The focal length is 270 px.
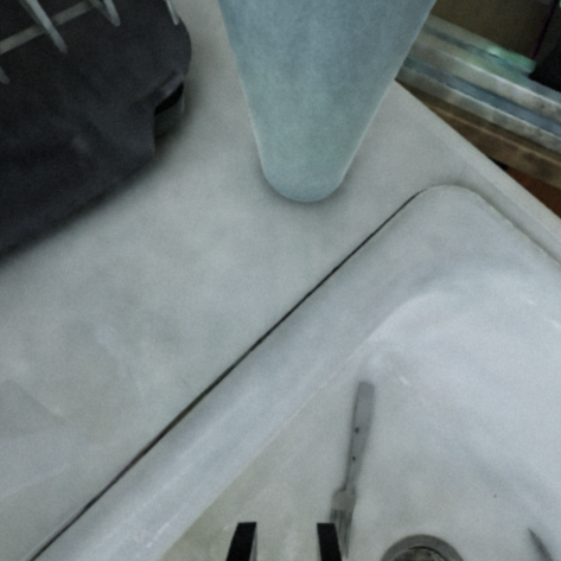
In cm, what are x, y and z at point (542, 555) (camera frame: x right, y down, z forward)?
(31.1, 32.9, 24.9)

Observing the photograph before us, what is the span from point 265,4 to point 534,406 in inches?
11.90

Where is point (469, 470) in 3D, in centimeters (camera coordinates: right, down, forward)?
(23.5, 24.0, 28.4)

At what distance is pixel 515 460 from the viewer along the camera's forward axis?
263mm

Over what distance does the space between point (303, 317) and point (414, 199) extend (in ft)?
0.364

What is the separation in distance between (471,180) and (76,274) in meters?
0.273

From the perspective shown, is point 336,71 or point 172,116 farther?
point 172,116

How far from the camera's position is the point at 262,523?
26.6 centimetres

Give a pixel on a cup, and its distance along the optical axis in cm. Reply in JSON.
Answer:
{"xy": [352, 26], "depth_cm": 9.2}

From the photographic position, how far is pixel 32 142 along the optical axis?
186mm

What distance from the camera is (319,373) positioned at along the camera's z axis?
14.2 cm

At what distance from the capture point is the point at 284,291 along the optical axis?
0.174m

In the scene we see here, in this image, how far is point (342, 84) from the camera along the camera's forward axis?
0.362 ft

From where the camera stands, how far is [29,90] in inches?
7.79

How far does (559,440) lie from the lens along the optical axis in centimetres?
19.7

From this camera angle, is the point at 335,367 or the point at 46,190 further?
the point at 46,190

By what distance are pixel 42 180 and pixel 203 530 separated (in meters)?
0.344
